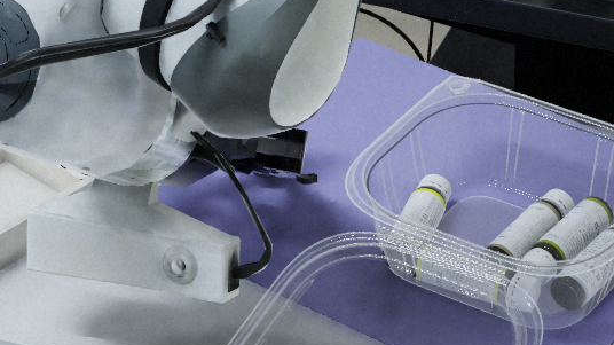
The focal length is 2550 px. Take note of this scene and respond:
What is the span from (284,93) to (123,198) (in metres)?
0.20

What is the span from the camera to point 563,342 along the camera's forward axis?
152.0 centimetres

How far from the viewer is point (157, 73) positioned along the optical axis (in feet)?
4.42

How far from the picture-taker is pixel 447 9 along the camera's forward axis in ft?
5.87

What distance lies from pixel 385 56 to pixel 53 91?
1.606 ft

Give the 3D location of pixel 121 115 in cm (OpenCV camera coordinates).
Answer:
(-10.0, -3.1, 138.6)

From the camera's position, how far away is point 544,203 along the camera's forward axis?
5.219ft

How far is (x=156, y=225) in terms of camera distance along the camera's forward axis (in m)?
1.47

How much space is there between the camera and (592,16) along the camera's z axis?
1.75 metres

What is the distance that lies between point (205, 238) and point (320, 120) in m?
0.28

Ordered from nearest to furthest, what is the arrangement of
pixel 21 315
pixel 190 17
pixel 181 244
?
pixel 190 17 → pixel 181 244 → pixel 21 315

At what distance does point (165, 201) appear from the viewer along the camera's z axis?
1649 millimetres

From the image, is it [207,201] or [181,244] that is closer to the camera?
[181,244]

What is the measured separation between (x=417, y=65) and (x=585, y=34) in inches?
4.65

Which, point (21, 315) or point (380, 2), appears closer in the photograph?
point (21, 315)

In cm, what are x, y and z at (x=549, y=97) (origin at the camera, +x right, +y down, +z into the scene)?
(17.7, -5.4, 186.2)

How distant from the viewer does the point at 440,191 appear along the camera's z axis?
1.61m

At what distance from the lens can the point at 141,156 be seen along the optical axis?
1.43m

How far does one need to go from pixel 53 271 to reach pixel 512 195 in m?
0.32

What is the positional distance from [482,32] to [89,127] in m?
0.55

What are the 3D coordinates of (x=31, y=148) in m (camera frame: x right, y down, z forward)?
(-0.147, -0.013, 1.361)

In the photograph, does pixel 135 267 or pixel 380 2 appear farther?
pixel 380 2

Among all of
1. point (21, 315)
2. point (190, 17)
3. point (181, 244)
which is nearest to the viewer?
point (190, 17)
